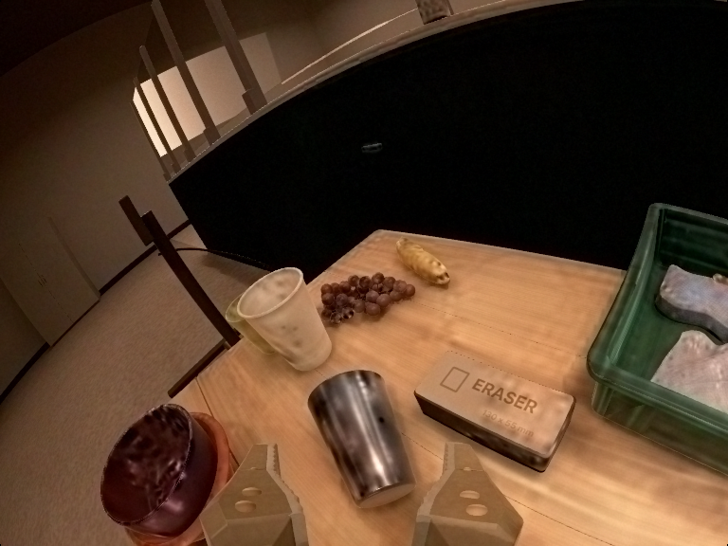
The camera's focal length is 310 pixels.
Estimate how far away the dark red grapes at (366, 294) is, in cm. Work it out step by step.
Actual size ≈ 12.1 cm
Edge pixels: (323, 304), (412, 285)
Size in the image = √((412 − 323)² + (304 − 285)²) = 91 px
Depth = focal length × actual size ÷ size in the image = 310 × 12.1 ÷ 91 = 41.2 cm
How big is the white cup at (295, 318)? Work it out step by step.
Actual size ≈ 12.7 cm
Edge pixels: (256, 280), (330, 351)
Size in the image = √((330 − 256)² + (351 − 280)²) = 103 px
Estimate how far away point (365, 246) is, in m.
0.587
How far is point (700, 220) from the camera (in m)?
0.195
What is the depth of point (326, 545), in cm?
18.7
